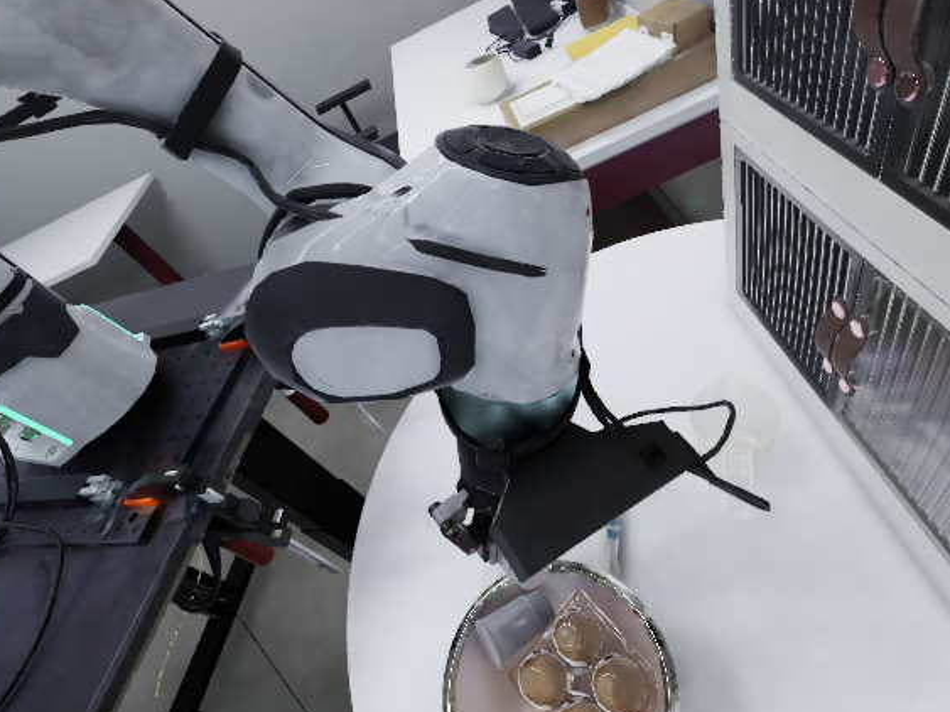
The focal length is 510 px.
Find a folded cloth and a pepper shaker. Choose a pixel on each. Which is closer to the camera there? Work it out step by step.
Folded cloth: pixel (626, 54), depth ≈ 106.1 cm
Pepper shaker: pixel (495, 633), depth ≈ 44.9 cm
Compare the depths: 44.9 < 106.1
Closer to the camera: pepper shaker
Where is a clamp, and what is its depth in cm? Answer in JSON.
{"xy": [267, 530], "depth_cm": 55.0}
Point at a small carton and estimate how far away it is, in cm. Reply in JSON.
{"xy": [696, 27], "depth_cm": 101.3}
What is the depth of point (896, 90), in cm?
27.4
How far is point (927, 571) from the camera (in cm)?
43.4
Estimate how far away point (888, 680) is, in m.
0.405
